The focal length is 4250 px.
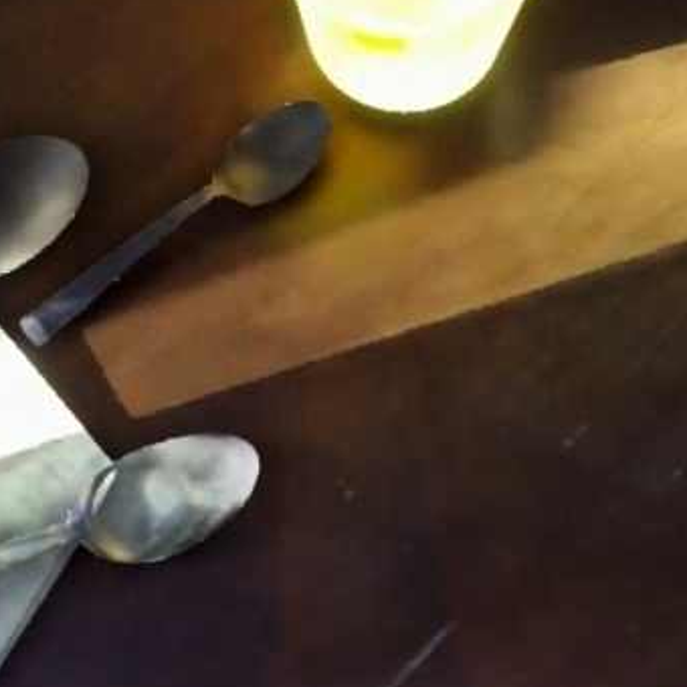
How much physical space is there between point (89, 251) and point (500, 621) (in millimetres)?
164

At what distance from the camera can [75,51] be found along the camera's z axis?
1.27 metres

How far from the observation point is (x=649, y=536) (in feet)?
4.01

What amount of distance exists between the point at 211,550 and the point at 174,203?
0.355ft

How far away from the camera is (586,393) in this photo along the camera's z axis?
1237 mm

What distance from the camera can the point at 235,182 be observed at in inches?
49.38

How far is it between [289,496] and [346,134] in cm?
11.5

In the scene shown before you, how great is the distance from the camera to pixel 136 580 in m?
1.21

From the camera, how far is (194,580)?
1.21 meters

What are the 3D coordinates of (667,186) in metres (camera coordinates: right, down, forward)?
(0.096, -0.047, 1.261)

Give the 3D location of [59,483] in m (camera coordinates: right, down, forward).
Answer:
(-0.081, 0.040, 1.219)

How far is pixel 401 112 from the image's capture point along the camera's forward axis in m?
1.27

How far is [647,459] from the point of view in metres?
1.23

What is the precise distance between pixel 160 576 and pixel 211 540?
0.02m

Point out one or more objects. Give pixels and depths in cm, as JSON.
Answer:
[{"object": "spoon", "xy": [197, 498], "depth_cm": 122.1}, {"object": "silver utensil", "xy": [39, 188], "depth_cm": 124.4}]
